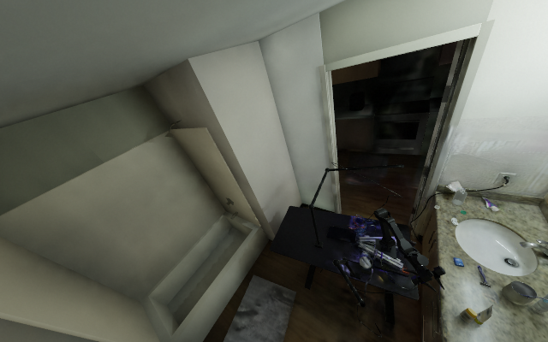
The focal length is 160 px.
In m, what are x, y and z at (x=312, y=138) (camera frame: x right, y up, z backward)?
(0.461, 0.390, -1.940)

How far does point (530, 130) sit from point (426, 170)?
2.205 ft

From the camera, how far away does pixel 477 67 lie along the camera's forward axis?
98.5cm

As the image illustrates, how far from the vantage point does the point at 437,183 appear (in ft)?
4.942

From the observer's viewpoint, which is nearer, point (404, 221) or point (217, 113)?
point (217, 113)

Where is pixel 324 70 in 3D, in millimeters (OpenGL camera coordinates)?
(437, 877, -1430)

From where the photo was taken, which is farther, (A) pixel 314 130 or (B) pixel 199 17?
(A) pixel 314 130

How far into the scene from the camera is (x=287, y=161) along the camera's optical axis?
232.4 cm

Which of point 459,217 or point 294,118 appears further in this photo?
point 294,118

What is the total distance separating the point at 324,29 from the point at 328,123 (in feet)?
2.515

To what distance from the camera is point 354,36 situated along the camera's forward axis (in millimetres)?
1205

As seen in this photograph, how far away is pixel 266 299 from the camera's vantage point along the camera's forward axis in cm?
196.3

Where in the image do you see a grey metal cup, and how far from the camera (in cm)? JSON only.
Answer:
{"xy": [512, 289], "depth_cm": 86.8}

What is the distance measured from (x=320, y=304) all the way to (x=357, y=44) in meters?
2.479

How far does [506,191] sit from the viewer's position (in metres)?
1.273

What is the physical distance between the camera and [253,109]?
1.674 metres

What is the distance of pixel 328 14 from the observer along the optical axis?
1.207 metres

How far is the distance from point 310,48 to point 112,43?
1.389 metres
